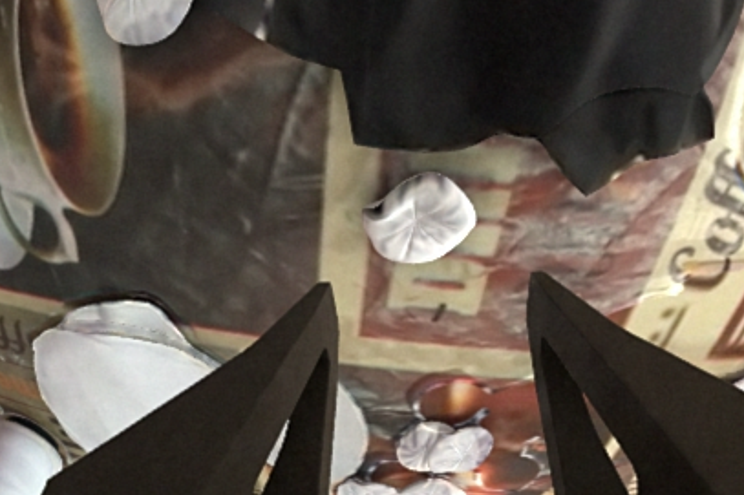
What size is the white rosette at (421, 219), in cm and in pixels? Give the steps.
Actual span ≈ 2.9 cm
Edges: (374, 249), (462, 193)
Span in pixels = √((462 - 374)² + (249 - 193)²) = 104 px
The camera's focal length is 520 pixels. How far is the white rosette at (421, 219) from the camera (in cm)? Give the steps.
Distance from the camera = focal length × actual span / span in pixels = 520 × 2.9 / 104 = 14.5 cm
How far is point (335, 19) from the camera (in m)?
0.113
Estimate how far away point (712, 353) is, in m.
0.184
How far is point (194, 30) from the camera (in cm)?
11.8
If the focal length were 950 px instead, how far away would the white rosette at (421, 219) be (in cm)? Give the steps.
Distance from the camera = focal length × actual span / span in pixels = 950 × 2.9 / 104 = 26.5 cm
